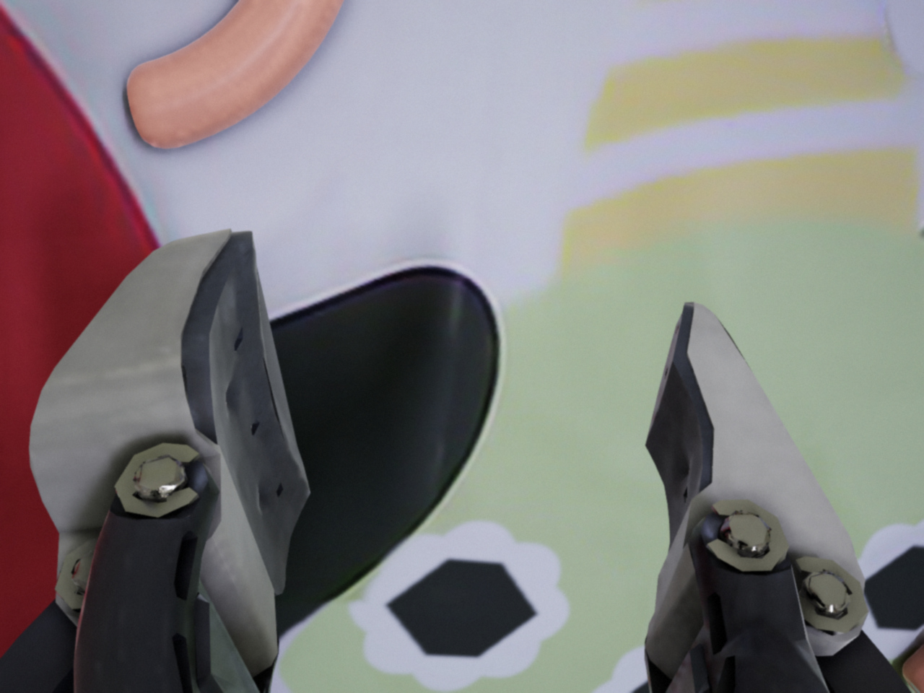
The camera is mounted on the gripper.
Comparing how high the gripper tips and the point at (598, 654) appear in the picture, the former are higher.
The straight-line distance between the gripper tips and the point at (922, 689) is 10.7 inches.
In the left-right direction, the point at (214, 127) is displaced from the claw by 2.4 inches left.
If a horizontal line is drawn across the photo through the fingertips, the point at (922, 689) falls below it.
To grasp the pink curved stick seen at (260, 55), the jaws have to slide left.
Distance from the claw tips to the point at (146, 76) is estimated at 3.7 inches.
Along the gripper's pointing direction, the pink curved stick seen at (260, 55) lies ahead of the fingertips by 2.5 inches.
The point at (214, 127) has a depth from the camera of 6.9 inches.
